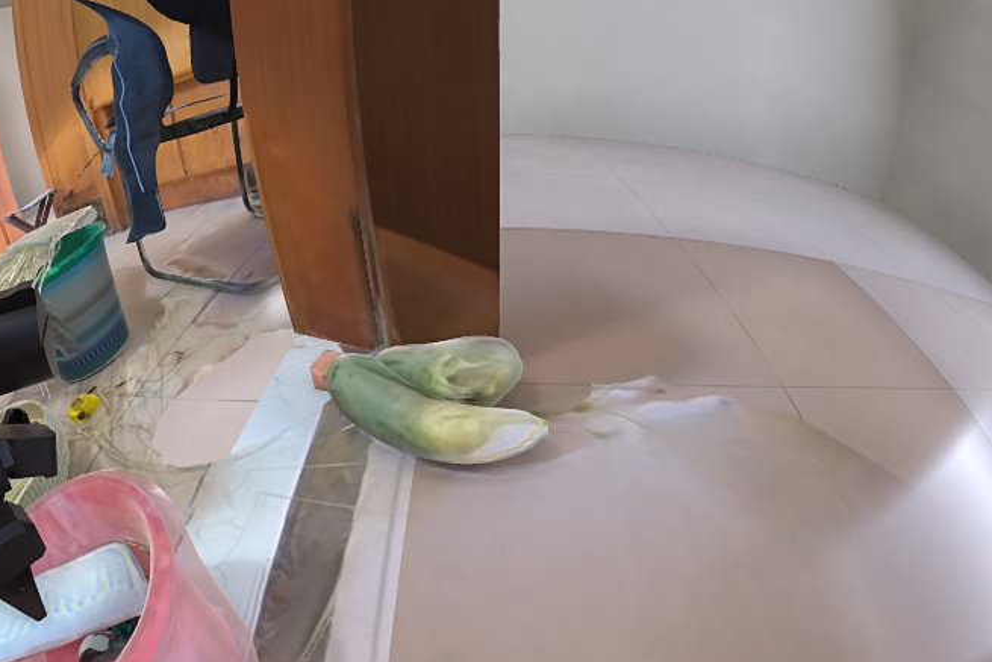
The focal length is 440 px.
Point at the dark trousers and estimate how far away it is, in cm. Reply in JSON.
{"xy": [132, 53], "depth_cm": 42.2}
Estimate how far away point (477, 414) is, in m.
0.491
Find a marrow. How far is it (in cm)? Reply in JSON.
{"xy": [465, 374], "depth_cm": 51.3}
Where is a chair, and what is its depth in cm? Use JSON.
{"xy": [209, 40], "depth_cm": 53.9}
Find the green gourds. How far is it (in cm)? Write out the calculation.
Pixel: (453, 432)
Opposite edges: (418, 456), (438, 397)
Span in the image = sqrt((438 - 418)^2 + (456 - 397)^2) = 62 px
Actual span: about 7.4 cm
Depth = focal length * actual span / span in the image = 440 * 7.4 / 62 = 52.5 cm
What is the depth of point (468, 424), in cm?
48.4
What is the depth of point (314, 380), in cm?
62.3
